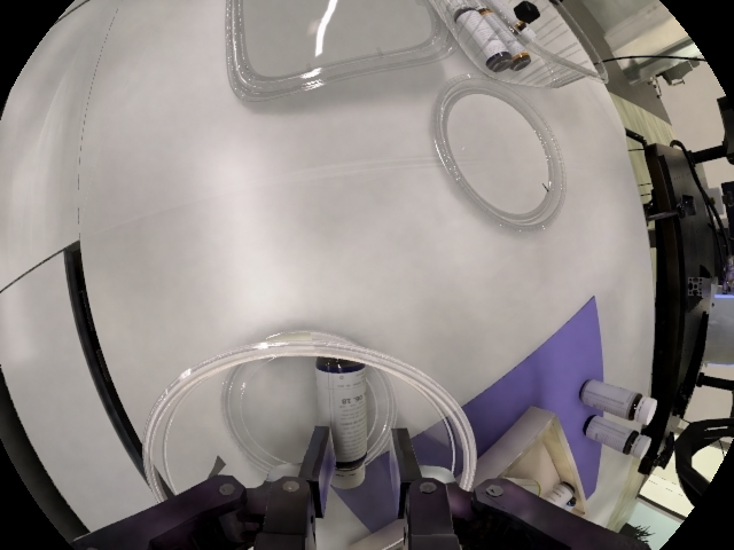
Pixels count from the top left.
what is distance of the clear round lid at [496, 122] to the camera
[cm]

16.3 cm

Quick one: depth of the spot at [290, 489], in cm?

6.1 cm

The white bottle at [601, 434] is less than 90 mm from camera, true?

no

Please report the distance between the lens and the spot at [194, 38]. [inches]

4.7 in

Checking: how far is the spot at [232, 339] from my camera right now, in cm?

12.9 cm

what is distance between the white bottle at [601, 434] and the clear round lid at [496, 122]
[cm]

29.4 cm

